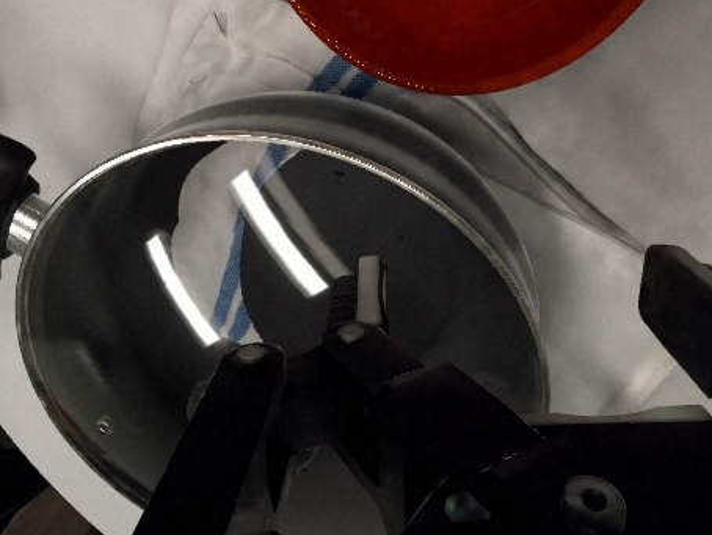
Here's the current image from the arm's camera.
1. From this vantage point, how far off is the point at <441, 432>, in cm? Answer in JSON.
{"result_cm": 8.5}
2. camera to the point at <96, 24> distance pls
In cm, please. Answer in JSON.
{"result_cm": 32.6}
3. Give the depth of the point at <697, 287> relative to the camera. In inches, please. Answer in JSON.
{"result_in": 5.3}
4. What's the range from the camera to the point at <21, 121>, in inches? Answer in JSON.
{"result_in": 14.3}
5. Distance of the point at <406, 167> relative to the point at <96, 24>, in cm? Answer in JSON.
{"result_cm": 20.2}
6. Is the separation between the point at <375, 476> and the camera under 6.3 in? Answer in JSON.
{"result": true}
